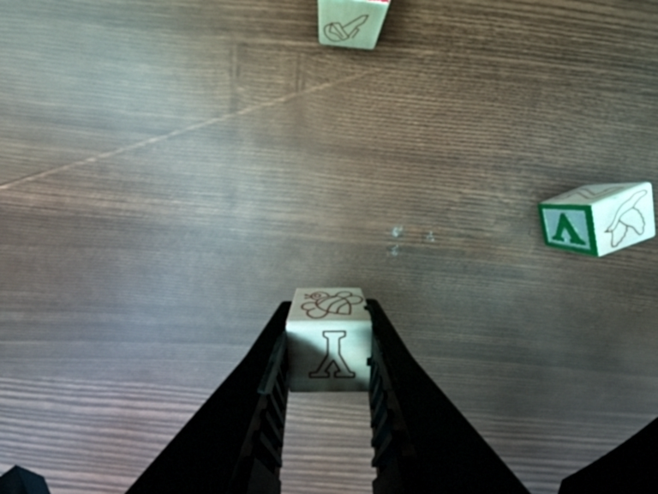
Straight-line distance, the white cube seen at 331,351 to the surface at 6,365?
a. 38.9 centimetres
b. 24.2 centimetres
b

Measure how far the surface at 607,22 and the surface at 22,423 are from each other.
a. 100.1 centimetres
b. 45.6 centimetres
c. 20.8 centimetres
b

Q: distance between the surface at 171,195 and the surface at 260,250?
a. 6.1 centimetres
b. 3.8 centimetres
a

